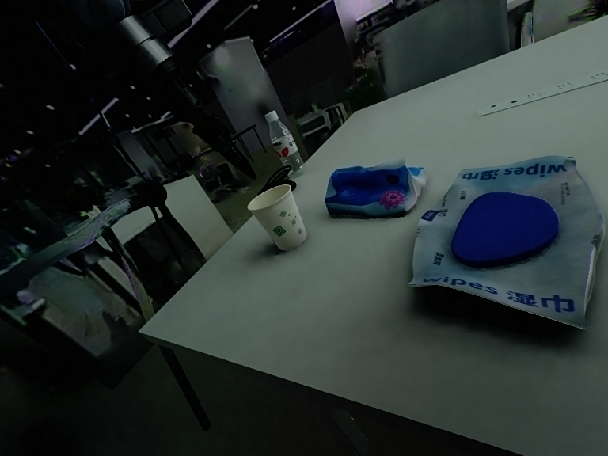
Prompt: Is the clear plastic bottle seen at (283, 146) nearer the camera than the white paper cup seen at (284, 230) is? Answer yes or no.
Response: no

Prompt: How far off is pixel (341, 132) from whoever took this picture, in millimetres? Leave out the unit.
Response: 948

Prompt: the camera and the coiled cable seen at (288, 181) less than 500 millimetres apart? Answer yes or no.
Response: no

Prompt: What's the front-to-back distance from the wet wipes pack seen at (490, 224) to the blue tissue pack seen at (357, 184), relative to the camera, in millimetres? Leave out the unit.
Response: 171

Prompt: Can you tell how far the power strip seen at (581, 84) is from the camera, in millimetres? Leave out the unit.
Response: 435

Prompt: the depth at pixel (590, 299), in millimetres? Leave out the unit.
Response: 171

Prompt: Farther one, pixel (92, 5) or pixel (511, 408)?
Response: pixel (92, 5)

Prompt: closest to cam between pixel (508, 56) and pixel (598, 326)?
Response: pixel (598, 326)

